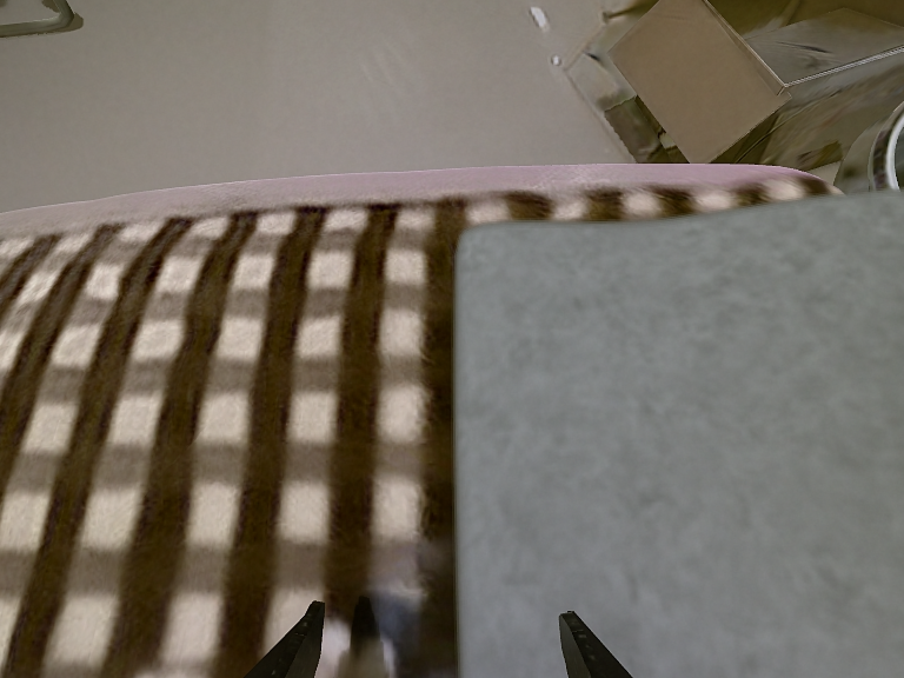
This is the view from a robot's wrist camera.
hmm, the spot at [339, 293]... left of my hand or right?
A) left B) right
A
displacement to the spot at [353, 181], fingertip origin, gripper axes
A) 4.3 cm left, 13.1 cm down, 10.6 cm forward B) 4.3 cm right, 13.1 cm up, 10.6 cm forward C) 4.3 cm left, 13.1 cm up, 10.6 cm forward D) 4.3 cm right, 13.1 cm down, 10.6 cm forward
C
Shift needed to aim at the spot at [261, 383], excluding any forward motion?
A) 6.5 cm right, 4.9 cm down B) 6.5 cm left, 4.9 cm up C) 6.5 cm right, 4.9 cm up D) 6.5 cm left, 4.9 cm down
B
